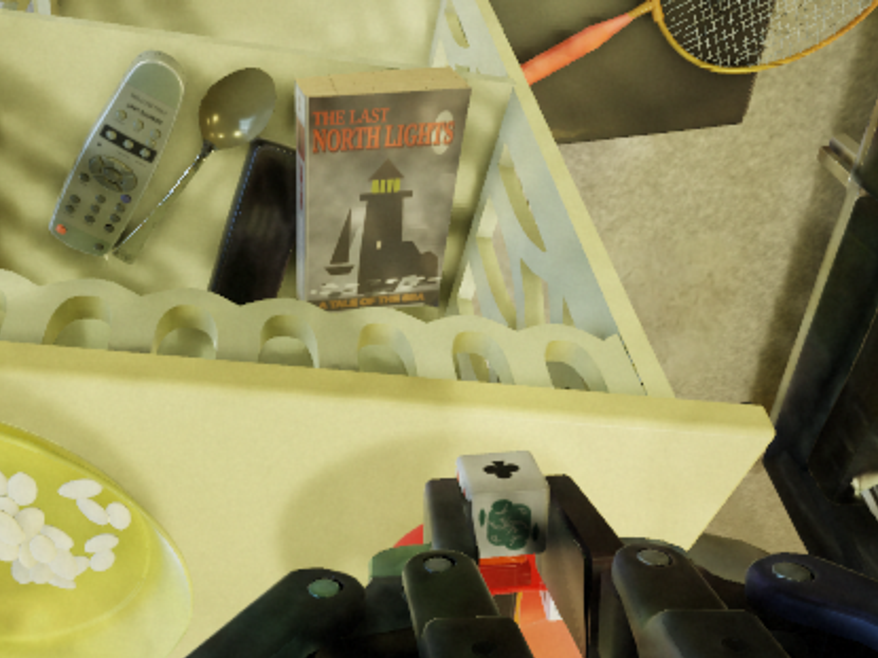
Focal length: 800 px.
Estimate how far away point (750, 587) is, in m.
0.12
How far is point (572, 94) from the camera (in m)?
0.95
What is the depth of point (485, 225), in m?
0.59
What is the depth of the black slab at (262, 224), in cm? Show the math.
Actual size ≈ 5.1 cm
Edge pixels: (228, 214), (295, 234)
Apparent size = √((295 - 228)² + (234 - 214)²) = 70 px
Distance = focal length × actual size / apparent size = 800 × 5.1 / 70 = 58.3 cm
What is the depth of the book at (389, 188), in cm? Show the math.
Actual size ≈ 10.9 cm
Edge pixels: (296, 190), (454, 188)
Apparent size = √((454 - 296)² + (190 - 188)²) = 158 px
Distance = focal length × actual size / apparent size = 800 × 10.9 / 158 = 55.2 cm
